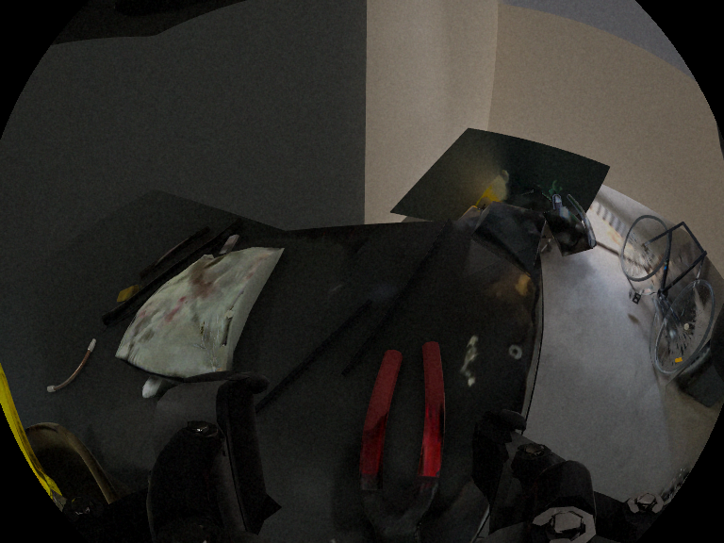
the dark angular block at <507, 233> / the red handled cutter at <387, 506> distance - 30.2 centimeters.
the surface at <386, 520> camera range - 9.9 centimeters.
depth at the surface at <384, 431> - 14.5 centimeters.
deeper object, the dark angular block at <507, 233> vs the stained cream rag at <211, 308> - The dark angular block.
